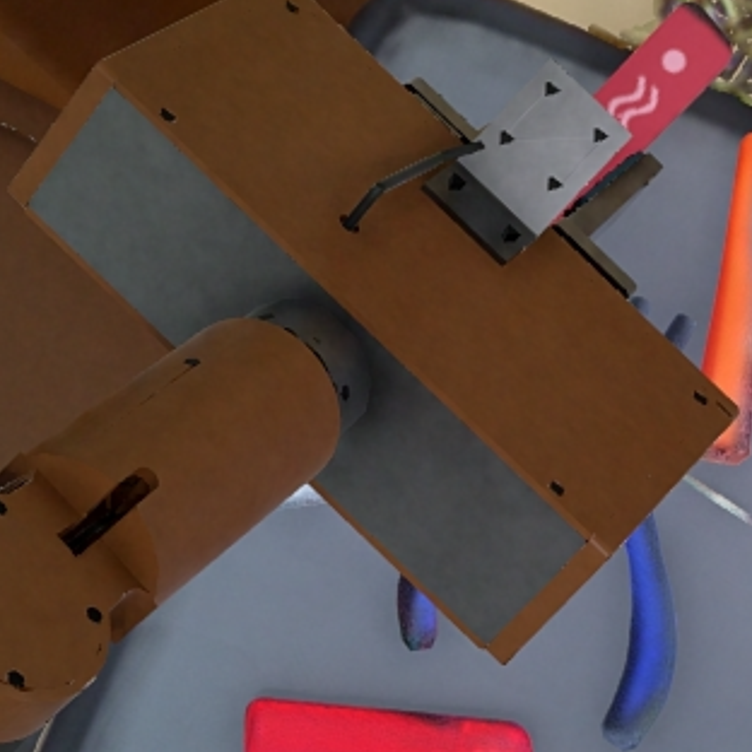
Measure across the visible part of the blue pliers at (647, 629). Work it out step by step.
True span ~ 6.1 cm
Opposite edges: (631, 749), (659, 540)
Apparent span = sqrt((659 - 631)**2 + (749 - 540)**2) = 211 px
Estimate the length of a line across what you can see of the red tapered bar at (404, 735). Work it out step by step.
True span ~ 8.2 cm
Opposite edges: (244, 735), (529, 735)
Apparent span = 529 - 244 = 285 px
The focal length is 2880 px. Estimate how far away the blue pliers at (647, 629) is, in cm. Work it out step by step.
Distance = focal length * true span / apparent span = 2880 * 6.1 / 211 = 83.3 cm
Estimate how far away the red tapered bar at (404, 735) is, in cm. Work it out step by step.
Distance = focal length * true span / apparent span = 2880 * 8.2 / 285 = 82.9 cm
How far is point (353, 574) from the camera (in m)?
0.843
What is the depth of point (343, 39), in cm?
70.4
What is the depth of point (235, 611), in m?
0.844
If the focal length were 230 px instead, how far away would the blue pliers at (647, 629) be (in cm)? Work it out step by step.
Distance = focal length * true span / apparent span = 230 * 6.1 / 211 = 6.6 cm
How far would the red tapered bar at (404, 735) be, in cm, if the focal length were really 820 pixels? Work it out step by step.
Distance = focal length * true span / apparent span = 820 * 8.2 / 285 = 23.6 cm
